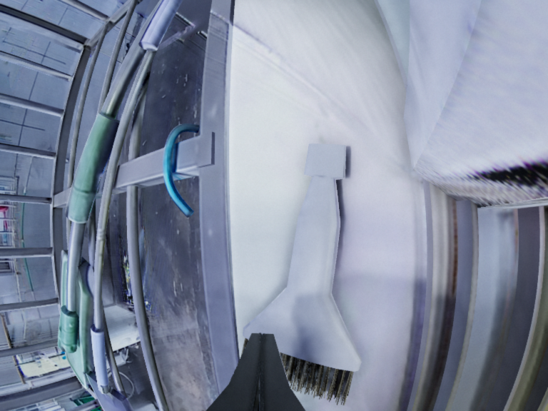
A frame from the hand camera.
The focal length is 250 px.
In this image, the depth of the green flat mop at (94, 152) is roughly 21.3 centimeters.
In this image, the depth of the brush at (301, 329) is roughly 12.1 centimeters.
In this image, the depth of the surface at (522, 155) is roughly 2.9 centimeters.
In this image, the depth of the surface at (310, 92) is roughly 13.9 centimeters.
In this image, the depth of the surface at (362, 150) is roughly 12.5 centimeters.
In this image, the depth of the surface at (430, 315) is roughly 9.3 centimeters.
